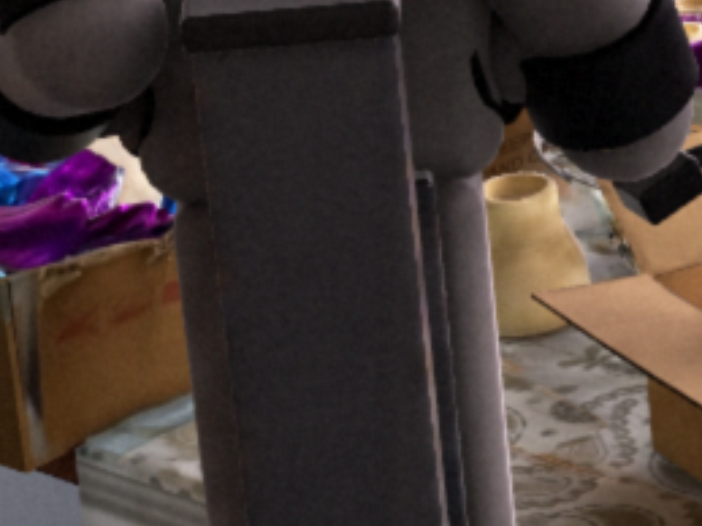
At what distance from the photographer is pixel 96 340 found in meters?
2.959

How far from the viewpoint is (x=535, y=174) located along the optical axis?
3094mm

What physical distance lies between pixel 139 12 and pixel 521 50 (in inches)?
8.89

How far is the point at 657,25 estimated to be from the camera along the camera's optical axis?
247.2 cm

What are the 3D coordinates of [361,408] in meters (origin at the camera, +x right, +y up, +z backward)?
(0.006, -0.075, -2.399)

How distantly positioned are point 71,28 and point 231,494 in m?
0.328

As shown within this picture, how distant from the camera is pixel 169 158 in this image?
8.215 feet

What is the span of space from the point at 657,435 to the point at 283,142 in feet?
1.935

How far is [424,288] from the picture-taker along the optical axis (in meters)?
2.458

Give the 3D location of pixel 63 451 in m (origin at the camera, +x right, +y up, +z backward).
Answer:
(-0.183, -0.120, -2.973)

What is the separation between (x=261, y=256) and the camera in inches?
93.25

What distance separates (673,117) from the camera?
250.1cm

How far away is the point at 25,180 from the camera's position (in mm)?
3089

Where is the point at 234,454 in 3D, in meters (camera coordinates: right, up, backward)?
(-0.064, -0.105, -2.558)

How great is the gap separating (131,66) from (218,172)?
7.5 centimetres

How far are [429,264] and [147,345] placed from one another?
1.715 feet

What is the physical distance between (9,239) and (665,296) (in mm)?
473

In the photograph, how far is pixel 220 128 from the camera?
7.688ft
